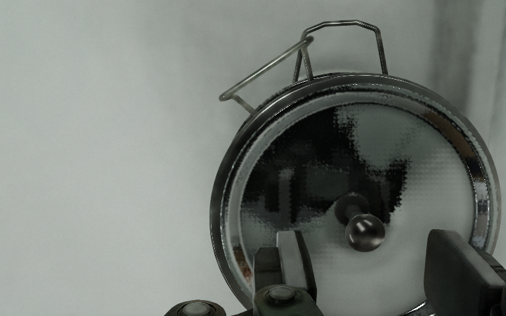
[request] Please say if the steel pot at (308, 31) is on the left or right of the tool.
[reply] Left.
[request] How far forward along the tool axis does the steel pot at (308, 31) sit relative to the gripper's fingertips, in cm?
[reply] About 6.5 centimeters.
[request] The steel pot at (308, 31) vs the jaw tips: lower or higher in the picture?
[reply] Higher.
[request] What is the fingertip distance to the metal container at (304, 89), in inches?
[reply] About 2.3 inches.
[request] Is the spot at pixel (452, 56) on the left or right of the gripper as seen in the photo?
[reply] Right.
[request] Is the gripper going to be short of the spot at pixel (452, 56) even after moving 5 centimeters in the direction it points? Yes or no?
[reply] Yes.
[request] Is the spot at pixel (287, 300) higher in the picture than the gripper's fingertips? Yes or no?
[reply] No.
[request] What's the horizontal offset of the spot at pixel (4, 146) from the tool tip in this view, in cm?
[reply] Left: 16.4 centimeters.
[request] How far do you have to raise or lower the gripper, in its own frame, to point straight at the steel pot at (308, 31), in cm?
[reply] Up: 6.4 centimeters.
